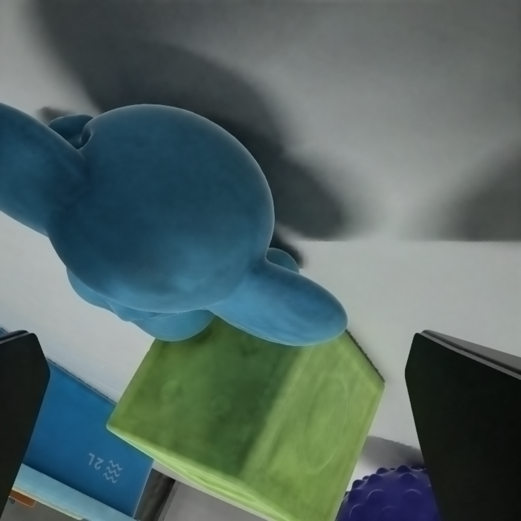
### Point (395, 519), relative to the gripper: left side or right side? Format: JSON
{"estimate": "right"}

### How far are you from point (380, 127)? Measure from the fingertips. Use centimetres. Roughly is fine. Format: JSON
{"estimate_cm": 5}

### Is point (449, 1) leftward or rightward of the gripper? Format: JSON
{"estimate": "right"}

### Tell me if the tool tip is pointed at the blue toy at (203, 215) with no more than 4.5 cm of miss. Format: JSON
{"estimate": true}

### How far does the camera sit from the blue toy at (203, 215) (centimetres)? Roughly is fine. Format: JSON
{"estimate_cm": 9}

